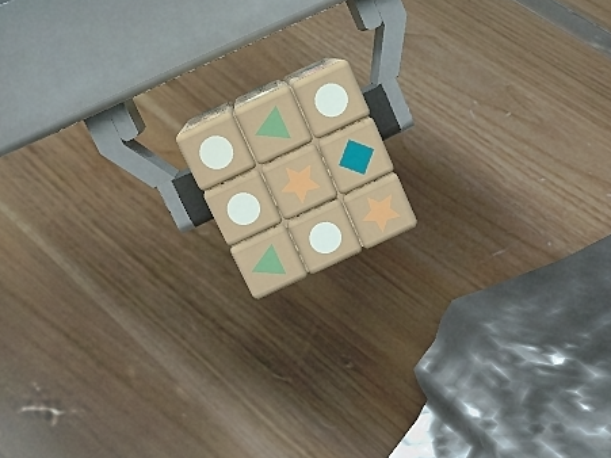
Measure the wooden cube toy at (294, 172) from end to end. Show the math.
Real span ≈ 6.1 cm
Endpoints: (256, 89), (336, 262)
Span in pixels = sqrt((336 - 256)^2 + (262 - 89)^2) = 191 px
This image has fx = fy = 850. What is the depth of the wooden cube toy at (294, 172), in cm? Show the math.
Distance = focal length * real span / span in pixels = 850 * 6.1 / 191 = 27.1 cm
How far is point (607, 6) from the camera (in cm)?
59.2
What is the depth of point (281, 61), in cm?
55.5
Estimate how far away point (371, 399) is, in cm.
43.1
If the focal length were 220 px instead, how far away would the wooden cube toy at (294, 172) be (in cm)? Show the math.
Distance = focal length * real span / span in pixels = 220 * 6.1 / 191 = 7.0 cm
